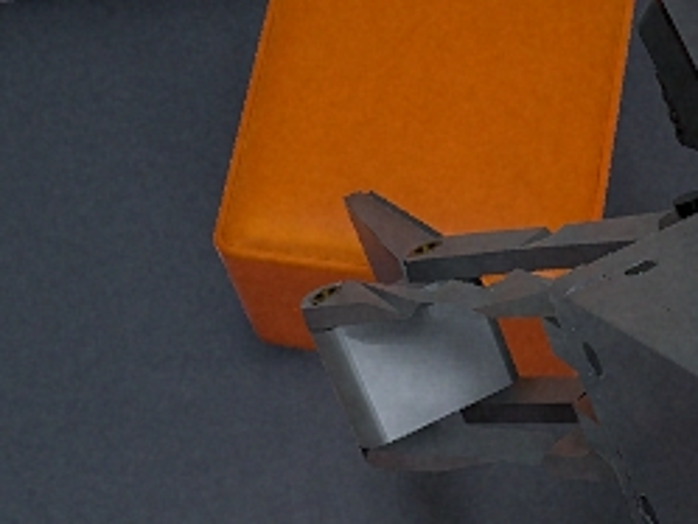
the spot at [231, 371] distance to camera (centimeters)	46.4
camera depth of the spot at [693, 441] (centimeters)	16.7
the spot at [679, 354] or the spot at [351, 460] in front	spot at [679, 354]
the spot at [503, 77] distance from lens (centimeters)	40.6
the spot at [615, 43] depth value (centimeters)	41.1
camera-to-spot at [430, 427] distance (centimeters)	25.8
